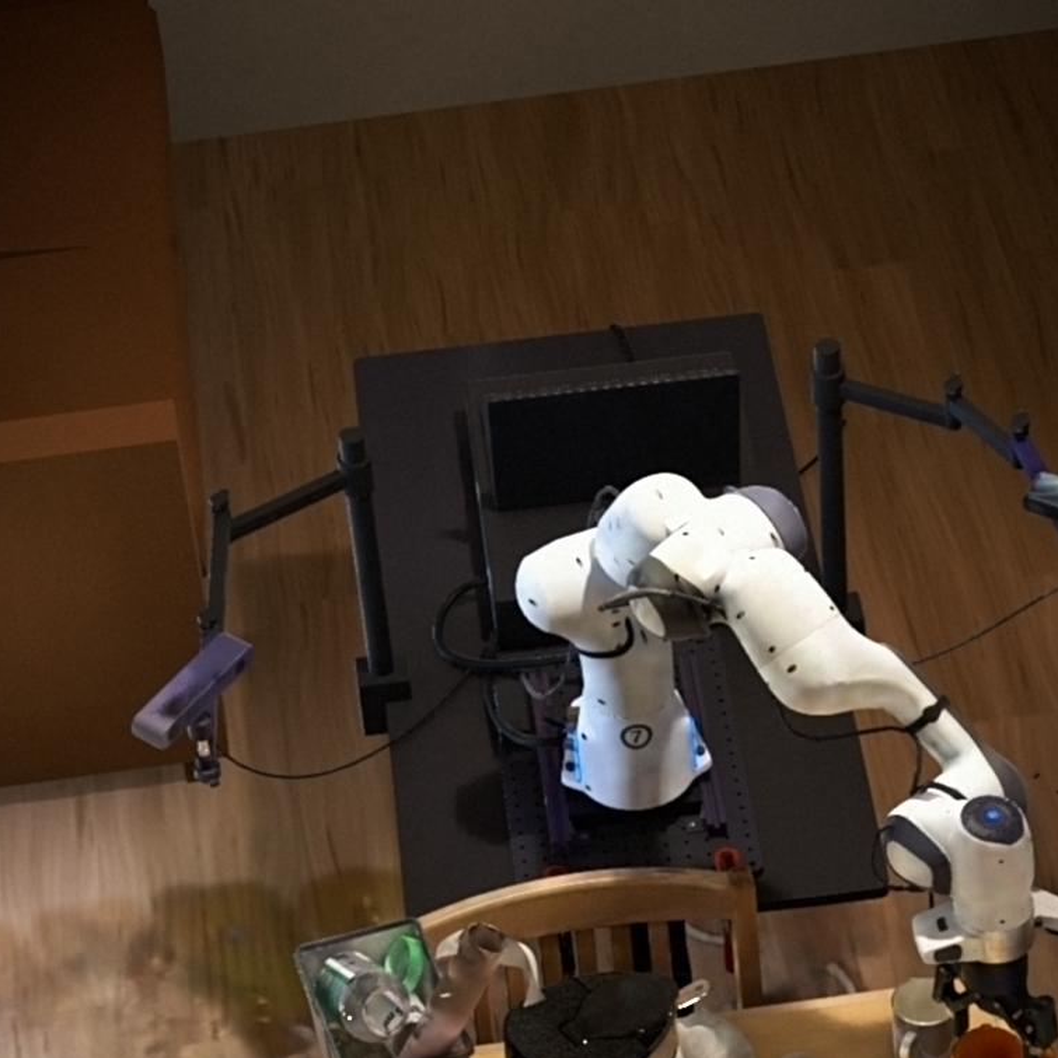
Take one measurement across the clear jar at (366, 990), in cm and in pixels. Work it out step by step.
Real size ≈ 7.8 cm
Endpoints: (342, 1027), (382, 967)
Size in the image = √((382 - 342)² + (1027 - 967)²) = 72 px
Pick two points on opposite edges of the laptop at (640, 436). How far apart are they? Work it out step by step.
Real size ≈ 33.2 cm
Endpoints: (488, 454), (739, 425)
Size in the image = √((739 - 488)² + (454 - 425)²) = 253 px
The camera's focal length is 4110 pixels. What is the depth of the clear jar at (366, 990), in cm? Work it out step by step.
Depth = focal length · real size / size in the image = 4110 · 7.8 / 72 = 445.2 cm
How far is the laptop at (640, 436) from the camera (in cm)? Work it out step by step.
Depth = focal length · real size / size in the image = 4110 · 33.2 / 253 = 539.3 cm
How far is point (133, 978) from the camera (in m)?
6.119
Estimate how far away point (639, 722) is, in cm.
502.0
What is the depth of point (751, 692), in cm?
532.4
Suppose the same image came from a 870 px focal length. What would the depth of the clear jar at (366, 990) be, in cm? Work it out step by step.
Depth = focal length · real size / size in the image = 870 · 7.8 / 72 = 94.2 cm
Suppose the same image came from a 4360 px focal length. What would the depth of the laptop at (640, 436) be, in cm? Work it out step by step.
Depth = focal length · real size / size in the image = 4360 · 33.2 / 253 = 572.1 cm
